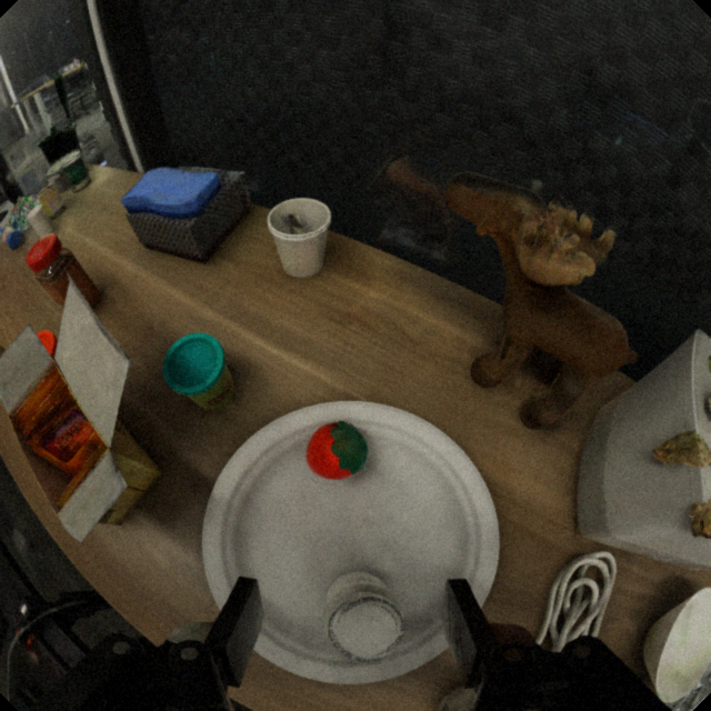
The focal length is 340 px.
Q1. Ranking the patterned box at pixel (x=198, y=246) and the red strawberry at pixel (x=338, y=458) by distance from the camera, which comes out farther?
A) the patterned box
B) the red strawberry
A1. A)

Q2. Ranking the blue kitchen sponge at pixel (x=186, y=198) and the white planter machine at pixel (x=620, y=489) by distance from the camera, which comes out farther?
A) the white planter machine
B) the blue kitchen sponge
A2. B)

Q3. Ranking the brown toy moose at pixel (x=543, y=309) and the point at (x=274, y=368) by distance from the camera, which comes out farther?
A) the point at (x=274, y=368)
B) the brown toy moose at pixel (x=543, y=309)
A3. A)

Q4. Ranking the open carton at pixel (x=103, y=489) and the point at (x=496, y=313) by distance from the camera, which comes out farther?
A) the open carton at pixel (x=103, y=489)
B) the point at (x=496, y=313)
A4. B)

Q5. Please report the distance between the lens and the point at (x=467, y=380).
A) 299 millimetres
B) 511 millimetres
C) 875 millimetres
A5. A)

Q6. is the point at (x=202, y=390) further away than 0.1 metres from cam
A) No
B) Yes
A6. B)

